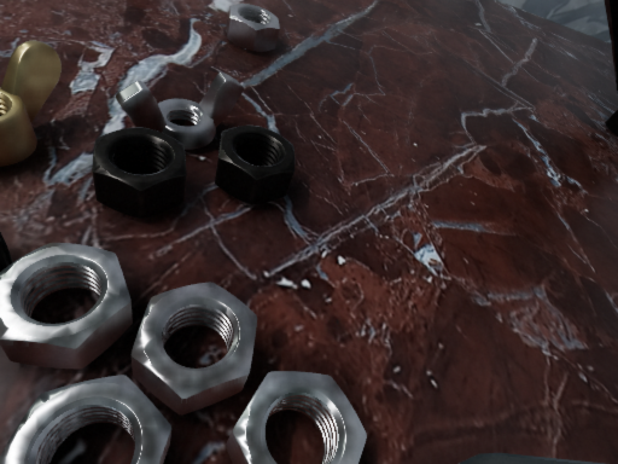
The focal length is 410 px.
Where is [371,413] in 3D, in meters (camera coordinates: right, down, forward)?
(0.015, 0.043, 0.097)

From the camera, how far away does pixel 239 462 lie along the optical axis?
2.99 inches

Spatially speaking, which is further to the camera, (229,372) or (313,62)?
(313,62)

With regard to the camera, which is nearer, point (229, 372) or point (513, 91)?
point (229, 372)

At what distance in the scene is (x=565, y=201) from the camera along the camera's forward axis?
0.187m

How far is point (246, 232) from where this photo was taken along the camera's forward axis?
0.402 ft

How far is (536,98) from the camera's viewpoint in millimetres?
261

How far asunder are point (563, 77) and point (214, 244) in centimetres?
31.0

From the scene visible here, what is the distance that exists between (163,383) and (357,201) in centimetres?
9.1

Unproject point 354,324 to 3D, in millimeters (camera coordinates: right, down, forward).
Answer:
(12, 25, 112)

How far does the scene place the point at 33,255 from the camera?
8.5cm

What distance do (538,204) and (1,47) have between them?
0.220m

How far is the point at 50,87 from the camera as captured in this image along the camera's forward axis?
0.122 metres

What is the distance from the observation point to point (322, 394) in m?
0.083

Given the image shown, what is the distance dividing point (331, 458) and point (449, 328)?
0.057 m

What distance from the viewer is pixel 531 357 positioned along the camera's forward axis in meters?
0.122

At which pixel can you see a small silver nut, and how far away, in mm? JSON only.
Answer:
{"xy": [204, 131], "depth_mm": 136}

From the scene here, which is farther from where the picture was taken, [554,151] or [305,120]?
[554,151]

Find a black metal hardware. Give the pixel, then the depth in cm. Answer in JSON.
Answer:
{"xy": [260, 145], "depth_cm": 13.5}

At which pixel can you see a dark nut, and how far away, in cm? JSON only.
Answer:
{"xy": [159, 191], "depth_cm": 11.0}
